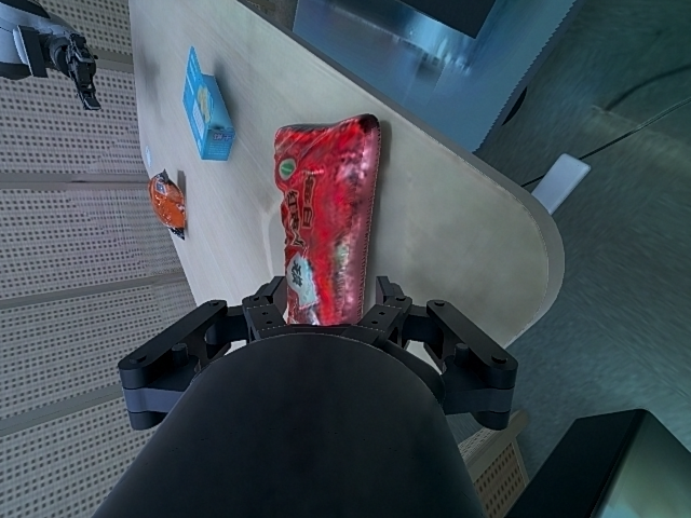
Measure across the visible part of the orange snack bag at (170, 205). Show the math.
Actual size: about 8.3 cm
Edge pixels: (155, 213), (184, 199)
Size in the image = sqrt((184 - 155)^2 + (213 - 199)^2) = 32 px
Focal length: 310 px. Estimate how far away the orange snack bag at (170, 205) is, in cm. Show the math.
Depth = focal length * actual size / size in the image = 310 * 8.3 / 32 = 80.4 cm
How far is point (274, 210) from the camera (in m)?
0.388
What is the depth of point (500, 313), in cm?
17.9
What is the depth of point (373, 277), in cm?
26.2
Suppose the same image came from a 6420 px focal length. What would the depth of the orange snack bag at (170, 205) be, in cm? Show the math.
Depth = focal length * actual size / size in the image = 6420 * 8.3 / 32 = 1665.2 cm
